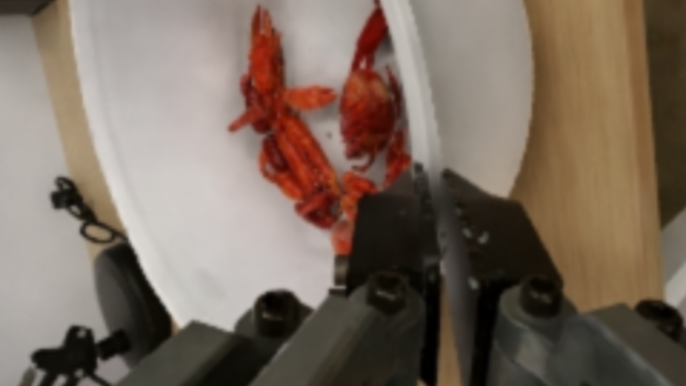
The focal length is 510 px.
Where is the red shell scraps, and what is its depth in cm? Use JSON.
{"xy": [381, 115], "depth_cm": 22.1}
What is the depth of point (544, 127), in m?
0.199
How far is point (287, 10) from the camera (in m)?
0.282
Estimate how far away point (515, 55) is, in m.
0.169
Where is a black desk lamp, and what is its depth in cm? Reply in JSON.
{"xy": [75, 358], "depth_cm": 48.3}
